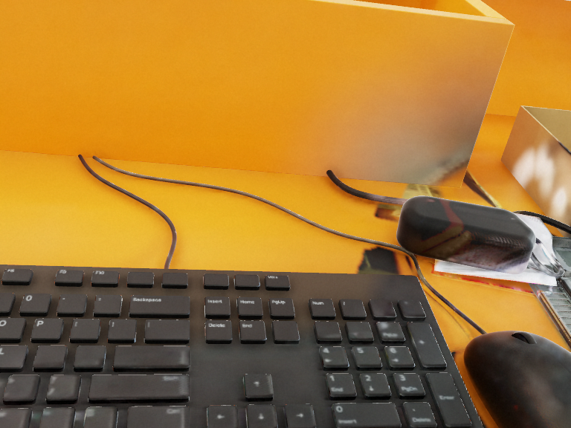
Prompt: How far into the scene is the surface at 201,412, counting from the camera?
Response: 295 mm

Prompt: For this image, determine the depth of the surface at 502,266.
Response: 445 mm

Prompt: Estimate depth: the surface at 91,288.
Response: 352 mm

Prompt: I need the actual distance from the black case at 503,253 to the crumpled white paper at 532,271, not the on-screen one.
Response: 31 mm

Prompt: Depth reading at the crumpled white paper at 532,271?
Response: 451 mm

